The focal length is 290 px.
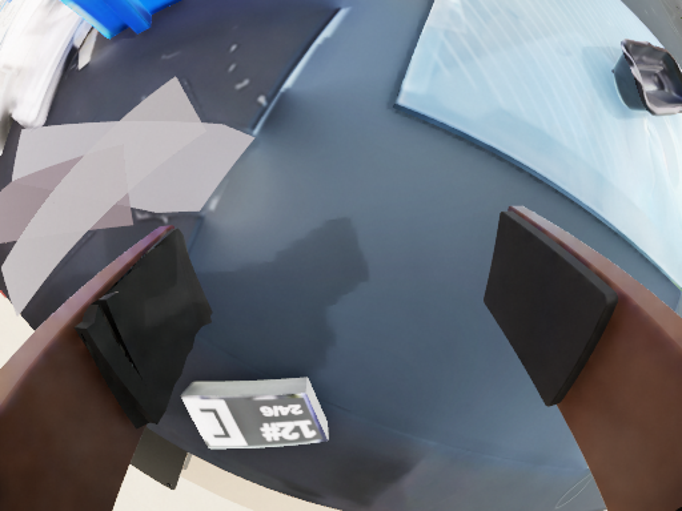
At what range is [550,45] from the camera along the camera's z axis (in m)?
0.11

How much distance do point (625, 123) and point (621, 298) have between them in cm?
18.9

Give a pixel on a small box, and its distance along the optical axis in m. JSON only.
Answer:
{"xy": [273, 401], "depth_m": 0.108}

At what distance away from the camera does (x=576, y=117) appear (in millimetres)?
110

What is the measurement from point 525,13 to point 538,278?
0.558ft

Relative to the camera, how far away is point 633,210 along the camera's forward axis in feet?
0.38

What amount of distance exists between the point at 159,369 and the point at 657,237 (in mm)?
268

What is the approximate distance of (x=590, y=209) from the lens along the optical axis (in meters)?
0.12

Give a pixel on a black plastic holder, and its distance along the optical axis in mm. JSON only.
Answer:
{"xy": [625, 91], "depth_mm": 98}

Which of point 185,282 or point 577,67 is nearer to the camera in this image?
point 185,282

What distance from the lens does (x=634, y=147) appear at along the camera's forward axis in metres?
0.11

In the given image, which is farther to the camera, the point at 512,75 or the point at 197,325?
the point at 512,75

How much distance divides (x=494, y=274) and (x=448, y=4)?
13.9cm

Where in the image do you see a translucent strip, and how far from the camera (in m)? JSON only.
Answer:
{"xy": [221, 151], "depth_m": 0.112}

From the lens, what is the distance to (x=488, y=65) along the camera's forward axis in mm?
108

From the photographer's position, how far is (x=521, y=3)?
10.3 centimetres

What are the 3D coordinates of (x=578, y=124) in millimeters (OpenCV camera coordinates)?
(128, -71, 111)

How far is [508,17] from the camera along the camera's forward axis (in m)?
0.10

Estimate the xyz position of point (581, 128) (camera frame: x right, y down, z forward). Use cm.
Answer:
(13.0, -6.9, 11.1)

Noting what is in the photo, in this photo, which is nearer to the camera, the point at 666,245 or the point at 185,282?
the point at 185,282
